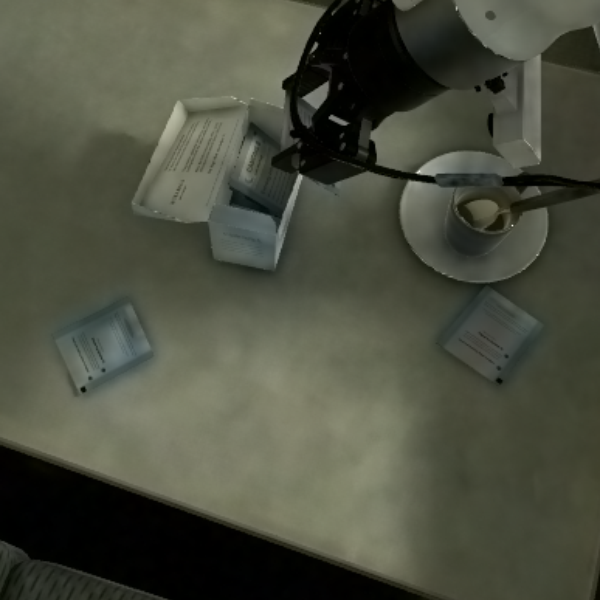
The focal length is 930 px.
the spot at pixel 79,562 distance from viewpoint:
49.3 in.
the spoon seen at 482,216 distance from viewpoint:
35.2 in.
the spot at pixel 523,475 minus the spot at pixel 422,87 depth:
9.4 in.
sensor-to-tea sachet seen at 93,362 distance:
34.2 in.
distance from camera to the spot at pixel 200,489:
33.0 in.
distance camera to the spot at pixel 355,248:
36.4 in.
